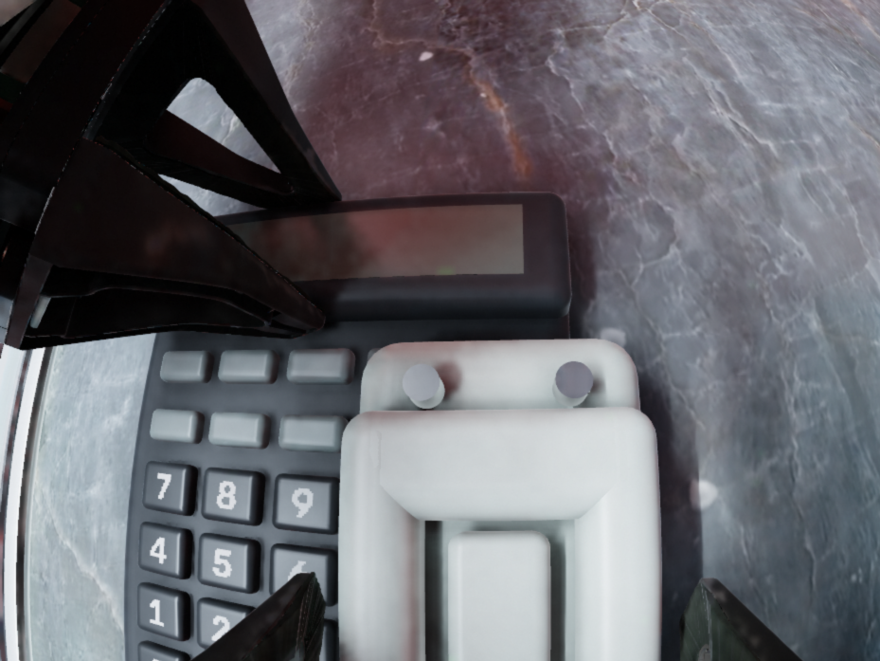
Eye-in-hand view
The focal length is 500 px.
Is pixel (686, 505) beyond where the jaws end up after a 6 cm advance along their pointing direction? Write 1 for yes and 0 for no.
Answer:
0
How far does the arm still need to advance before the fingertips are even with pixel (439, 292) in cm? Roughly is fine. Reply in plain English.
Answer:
In the pointing direction, the distance still to close between the jaws and pixel (439, 292) is 5 cm.
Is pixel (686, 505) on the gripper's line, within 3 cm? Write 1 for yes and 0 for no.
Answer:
0
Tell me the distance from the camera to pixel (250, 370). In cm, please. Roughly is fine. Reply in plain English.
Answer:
The range from the camera to pixel (250, 370) is 12 cm.
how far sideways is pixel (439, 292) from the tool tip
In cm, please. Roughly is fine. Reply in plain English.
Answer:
To line the gripper up with pixel (439, 292), it needs to move 2 cm to the left.
